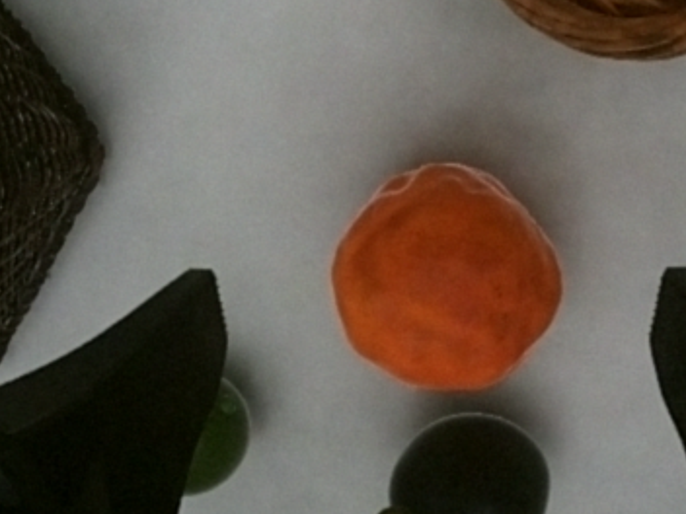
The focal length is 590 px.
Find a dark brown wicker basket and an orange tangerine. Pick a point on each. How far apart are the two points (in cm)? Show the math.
Dark brown wicker basket: at (24, 106), depth ≈ 20.7 cm
Orange tangerine: at (406, 271), depth ≈ 16.0 cm
Gap across the image ≈ 17.3 cm
Depth gap = 20.7 − 16.0 = 4.7 cm
Total distance = √(gap across the image² + depth gap²) = √(17.3² + 4.7²) = 17.9 cm
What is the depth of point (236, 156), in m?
0.24
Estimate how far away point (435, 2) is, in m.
0.20
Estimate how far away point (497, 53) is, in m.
0.20
